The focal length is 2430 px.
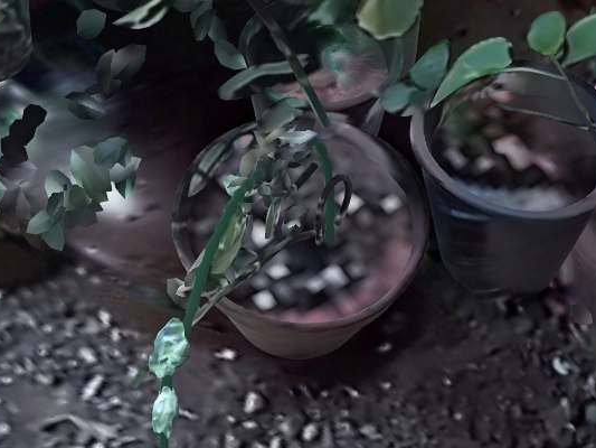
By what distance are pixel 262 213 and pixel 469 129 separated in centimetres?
22.7

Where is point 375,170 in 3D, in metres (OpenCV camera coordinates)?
(0.075, -0.052, 2.370)

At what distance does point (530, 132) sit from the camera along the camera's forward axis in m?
2.396

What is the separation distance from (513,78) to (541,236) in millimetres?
180

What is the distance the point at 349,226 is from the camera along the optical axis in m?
2.337

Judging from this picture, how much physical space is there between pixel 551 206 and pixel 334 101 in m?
0.244

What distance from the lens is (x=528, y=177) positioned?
236.6cm

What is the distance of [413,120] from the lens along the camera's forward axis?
2.363 m

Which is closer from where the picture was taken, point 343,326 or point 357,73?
point 343,326

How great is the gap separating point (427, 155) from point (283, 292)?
7.72 inches

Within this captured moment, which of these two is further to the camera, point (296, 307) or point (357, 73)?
point (357, 73)

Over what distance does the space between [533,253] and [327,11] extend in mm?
334

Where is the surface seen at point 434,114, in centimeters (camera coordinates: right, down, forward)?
(13.4, -10.7, 238.8)

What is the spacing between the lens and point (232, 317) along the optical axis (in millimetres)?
2298

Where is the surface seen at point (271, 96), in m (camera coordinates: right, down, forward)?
(-0.026, -0.124, 2.375)

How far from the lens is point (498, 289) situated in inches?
96.08

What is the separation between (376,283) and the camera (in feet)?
7.540

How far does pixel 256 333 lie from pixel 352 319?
0.113 meters

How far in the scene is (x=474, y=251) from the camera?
7.822ft

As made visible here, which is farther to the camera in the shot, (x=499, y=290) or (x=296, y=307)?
(x=499, y=290)

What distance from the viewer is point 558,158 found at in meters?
2.381
